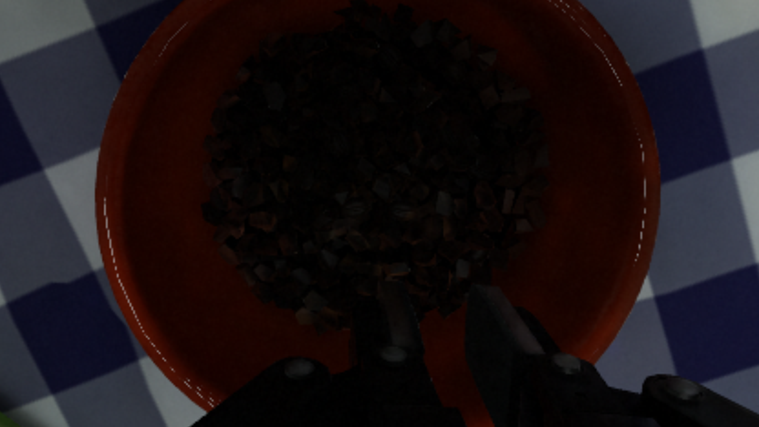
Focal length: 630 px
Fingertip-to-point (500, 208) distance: 70 millimeters.
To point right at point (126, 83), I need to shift 85 millimeters to the left and 60 millimeters up.
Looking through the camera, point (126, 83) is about 177 millimeters away.
